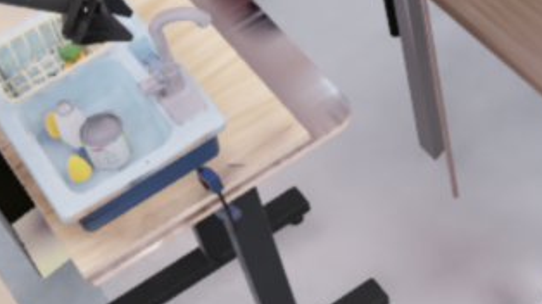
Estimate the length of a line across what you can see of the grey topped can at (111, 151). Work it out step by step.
Real size: about 6.1 cm
Edge pixels: (93, 162), (131, 141)
Apparent size = sqrt((131 - 93)^2 + (162 - 141)^2) = 43 px
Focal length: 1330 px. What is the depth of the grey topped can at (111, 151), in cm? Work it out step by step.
Depth = focal length * real size / apparent size = 1330 * 6.1 / 43 = 188.7 cm
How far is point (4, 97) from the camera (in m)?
1.975
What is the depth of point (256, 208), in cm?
208.6
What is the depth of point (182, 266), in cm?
258.0
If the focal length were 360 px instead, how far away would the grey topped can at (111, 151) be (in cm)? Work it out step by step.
Depth = focal length * real size / apparent size = 360 * 6.1 / 43 = 51.1 cm
